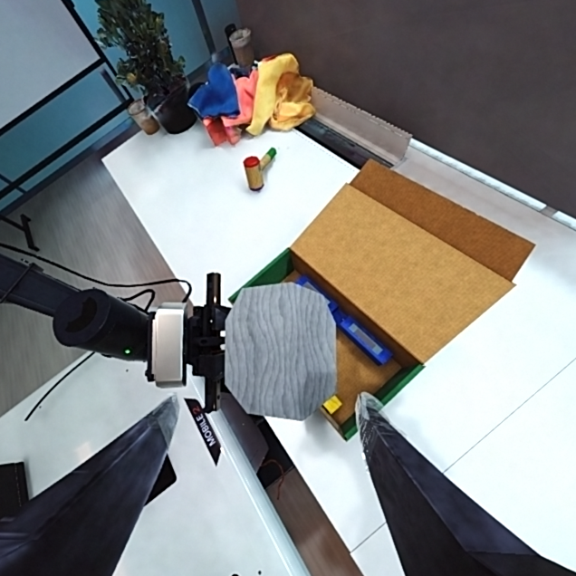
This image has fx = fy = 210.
point <384, 180> vertical displacement from gripper boresight, wrist camera: Up: 14 centimeters
the grey block at <274, 329> distance from fingertips: 5 centimeters
TCP to point <270, 340> along tool axis: 5 centimeters
fingertips → point <396, 298>: 32 centimeters
lateral move to align with point <384, 180>: Right: 17 centimeters
